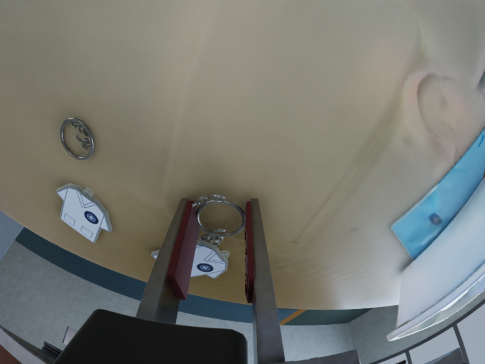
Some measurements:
### Left/right offset of the flat blue strip at [450, 190] with respect to the end effector?
Right 170 mm.

### Right or left: which way to slide the gripper toward the white plastic tag at [75, 203]?
Left.

### how far forward along the gripper's pointing direction is the flat blue strip at [450, 190] relative to the finger tips
6 mm.

